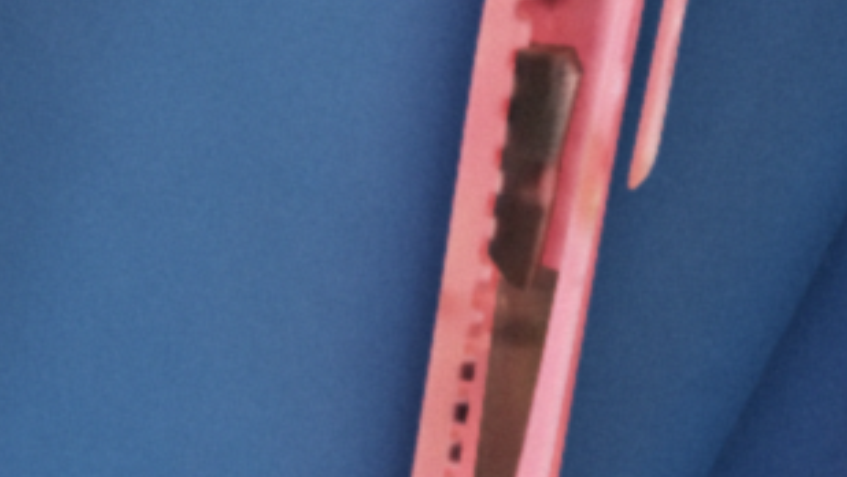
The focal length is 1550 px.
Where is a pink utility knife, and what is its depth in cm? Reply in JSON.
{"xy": [541, 39], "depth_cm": 15.3}
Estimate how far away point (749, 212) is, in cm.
18.9
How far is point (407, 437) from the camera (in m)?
0.179
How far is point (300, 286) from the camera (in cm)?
16.1
